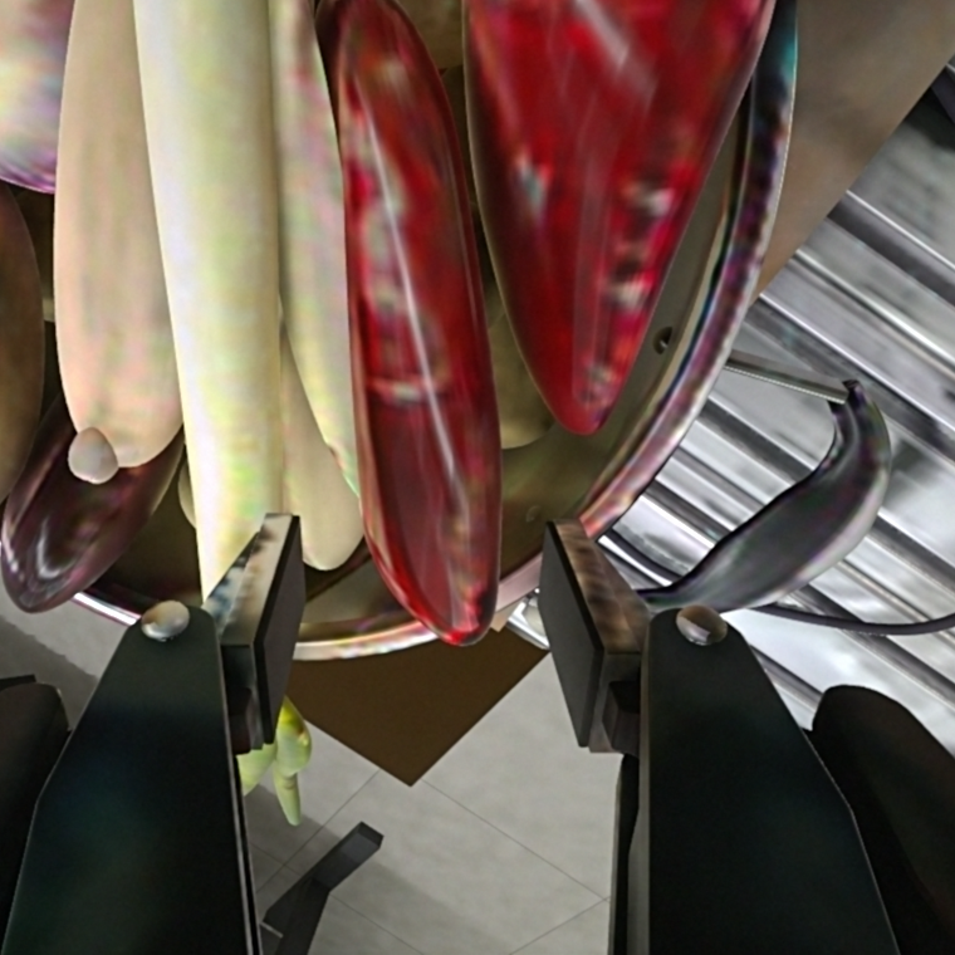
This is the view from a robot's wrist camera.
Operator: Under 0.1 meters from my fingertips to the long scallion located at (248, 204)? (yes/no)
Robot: Yes.
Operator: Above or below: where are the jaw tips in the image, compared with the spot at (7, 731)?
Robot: The jaw tips appear above the spot at (7, 731) in the image.
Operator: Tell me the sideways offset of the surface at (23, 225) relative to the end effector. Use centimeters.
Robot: For the surface at (23, 225): 11.8 centimeters left.
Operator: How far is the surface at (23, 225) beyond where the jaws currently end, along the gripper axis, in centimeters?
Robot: Estimated 10.4 centimeters.
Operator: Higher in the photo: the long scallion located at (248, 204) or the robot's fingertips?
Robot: The long scallion located at (248, 204) is higher in the photo.
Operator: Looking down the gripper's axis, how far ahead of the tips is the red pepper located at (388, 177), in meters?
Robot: 0.009 meters more.
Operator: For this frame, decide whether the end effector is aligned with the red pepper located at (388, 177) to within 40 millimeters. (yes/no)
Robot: No.
